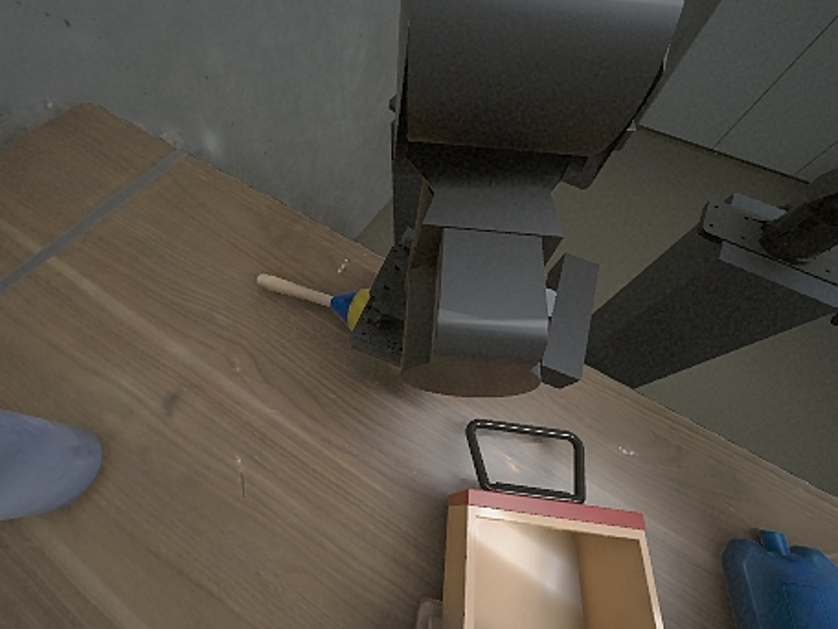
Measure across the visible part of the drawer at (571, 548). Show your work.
Real size ≈ 12.9 cm
Edge pixels: (447, 548), (648, 548)
Size in the image = 648 - 447 = 201 px
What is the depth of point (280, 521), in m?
0.283
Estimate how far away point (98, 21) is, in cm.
49.1
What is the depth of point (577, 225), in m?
1.573
